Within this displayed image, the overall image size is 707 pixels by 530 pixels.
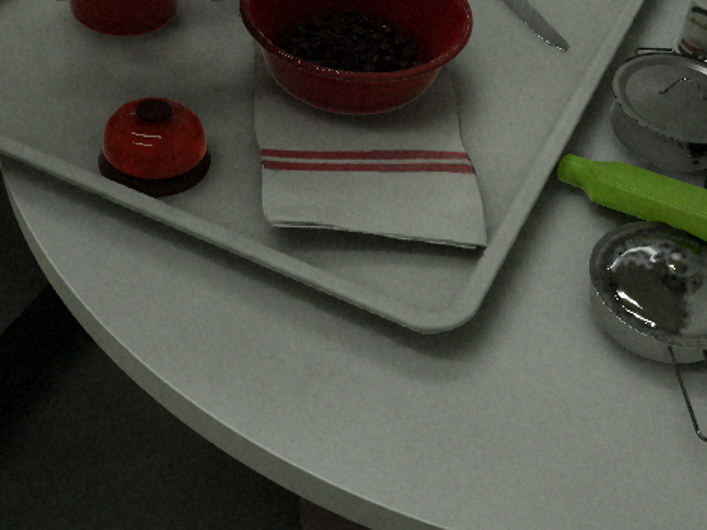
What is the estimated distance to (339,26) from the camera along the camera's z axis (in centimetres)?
77.8

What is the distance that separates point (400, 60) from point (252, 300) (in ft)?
0.819

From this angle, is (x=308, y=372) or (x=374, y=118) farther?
(x=374, y=118)

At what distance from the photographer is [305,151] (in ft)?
2.316

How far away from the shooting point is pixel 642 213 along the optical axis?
2.199 feet

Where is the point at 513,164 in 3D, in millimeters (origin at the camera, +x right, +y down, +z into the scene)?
(110, -69, 723)

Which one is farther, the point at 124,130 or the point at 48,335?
the point at 48,335

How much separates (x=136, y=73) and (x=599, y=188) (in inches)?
13.19

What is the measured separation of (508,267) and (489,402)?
0.107m

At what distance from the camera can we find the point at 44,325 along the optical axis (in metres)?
1.437

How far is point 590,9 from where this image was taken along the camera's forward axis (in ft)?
2.837

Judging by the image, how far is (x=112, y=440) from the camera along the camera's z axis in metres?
1.400

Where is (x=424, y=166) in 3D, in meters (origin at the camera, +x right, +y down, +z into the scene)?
(0.047, -0.066, 0.703)

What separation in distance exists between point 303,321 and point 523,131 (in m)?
0.235

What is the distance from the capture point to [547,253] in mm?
676

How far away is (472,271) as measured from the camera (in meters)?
0.643

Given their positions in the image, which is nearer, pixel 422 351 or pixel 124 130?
pixel 422 351
